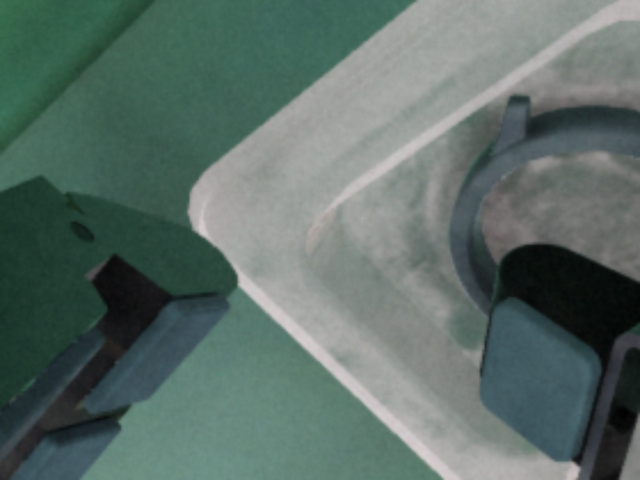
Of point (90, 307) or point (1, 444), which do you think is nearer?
point (1, 444)

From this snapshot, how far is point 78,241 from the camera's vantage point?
0.135 metres

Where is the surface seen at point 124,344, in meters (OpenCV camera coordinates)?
(-0.028, 0.015, 0.147)

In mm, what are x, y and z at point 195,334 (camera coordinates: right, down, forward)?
(-19, 14, 157)

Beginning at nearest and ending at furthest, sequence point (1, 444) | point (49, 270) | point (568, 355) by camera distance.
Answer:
point (1, 444), point (49, 270), point (568, 355)

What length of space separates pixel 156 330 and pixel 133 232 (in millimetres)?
15

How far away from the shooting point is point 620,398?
0.149 metres

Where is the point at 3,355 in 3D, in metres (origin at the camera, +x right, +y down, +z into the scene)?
(-0.032, 0.012, 0.105)

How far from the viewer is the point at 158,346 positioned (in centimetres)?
14.9

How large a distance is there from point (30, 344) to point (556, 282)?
81 mm

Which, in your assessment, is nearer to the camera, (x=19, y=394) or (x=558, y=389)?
(x=19, y=394)

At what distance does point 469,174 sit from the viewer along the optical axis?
18.0cm

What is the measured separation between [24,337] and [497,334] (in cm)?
7.5

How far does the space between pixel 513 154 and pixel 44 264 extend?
82 millimetres

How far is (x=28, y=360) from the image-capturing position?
10.7 centimetres

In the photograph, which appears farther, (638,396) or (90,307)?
(638,396)

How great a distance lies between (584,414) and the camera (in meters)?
0.150

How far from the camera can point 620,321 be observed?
15.0 centimetres

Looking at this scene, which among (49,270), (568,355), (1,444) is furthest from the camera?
(568,355)

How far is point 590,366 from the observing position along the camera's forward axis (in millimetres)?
145

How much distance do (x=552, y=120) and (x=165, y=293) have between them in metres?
0.071

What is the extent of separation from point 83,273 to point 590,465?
3.15 inches

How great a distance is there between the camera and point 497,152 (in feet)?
0.572
